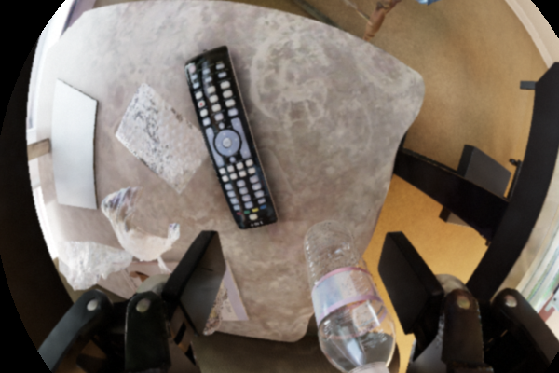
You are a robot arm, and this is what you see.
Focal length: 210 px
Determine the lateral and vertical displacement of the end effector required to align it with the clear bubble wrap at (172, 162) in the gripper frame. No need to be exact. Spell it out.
fifteen centimetres to the left, one centimetre up
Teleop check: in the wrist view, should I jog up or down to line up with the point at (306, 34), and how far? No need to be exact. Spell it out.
fifteen centimetres up
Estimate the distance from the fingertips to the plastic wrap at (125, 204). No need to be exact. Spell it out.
twenty-three centimetres
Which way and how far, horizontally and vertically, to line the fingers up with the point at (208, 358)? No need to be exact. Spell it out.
seventeen centimetres to the left, thirty-four centimetres down
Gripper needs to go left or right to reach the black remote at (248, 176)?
left
